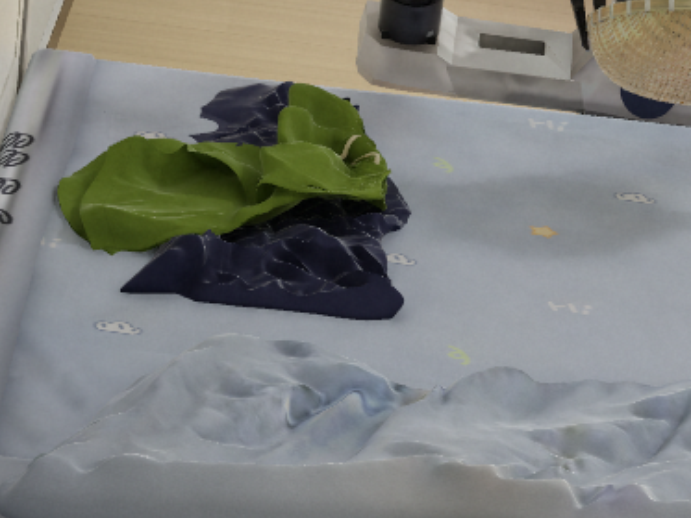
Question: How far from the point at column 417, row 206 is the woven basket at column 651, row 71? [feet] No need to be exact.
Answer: 1 ft

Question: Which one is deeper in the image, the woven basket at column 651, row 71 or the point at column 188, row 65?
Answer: the point at column 188, row 65

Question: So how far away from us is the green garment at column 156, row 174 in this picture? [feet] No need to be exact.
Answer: 15 ft

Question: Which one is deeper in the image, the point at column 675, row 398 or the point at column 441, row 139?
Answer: the point at column 441, row 139

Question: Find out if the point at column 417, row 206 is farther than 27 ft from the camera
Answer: no

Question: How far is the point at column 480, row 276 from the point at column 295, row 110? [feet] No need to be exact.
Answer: 1 ft

